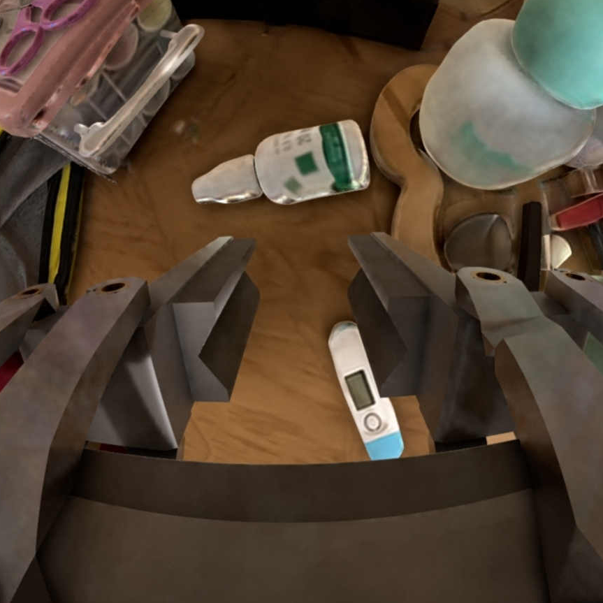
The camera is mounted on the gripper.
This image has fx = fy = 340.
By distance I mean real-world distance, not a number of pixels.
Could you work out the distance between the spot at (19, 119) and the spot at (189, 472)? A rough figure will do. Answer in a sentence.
The estimated distance from the spot at (189, 472) to the spot at (19, 119) is 14 cm.
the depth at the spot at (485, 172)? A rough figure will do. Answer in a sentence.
From where the picture was taken, the spot at (485, 172) is about 11 cm away.
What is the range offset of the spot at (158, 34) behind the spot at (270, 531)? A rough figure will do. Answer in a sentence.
Along the optical axis, the spot at (158, 34) is offset behind the spot at (270, 531) by 10 cm.
